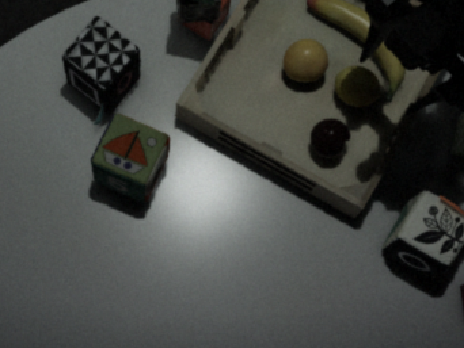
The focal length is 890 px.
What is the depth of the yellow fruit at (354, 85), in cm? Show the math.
Actual size: about 5.9 cm
Endpoints: (335, 85), (379, 85)
Size in the image = 379 - 335 = 44 px
Distance from the camera = focal length * actual size / size in the image = 890 * 5.9 / 44 = 119.3 cm
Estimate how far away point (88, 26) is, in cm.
114.9
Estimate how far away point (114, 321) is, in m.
1.15
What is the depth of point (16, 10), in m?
2.01
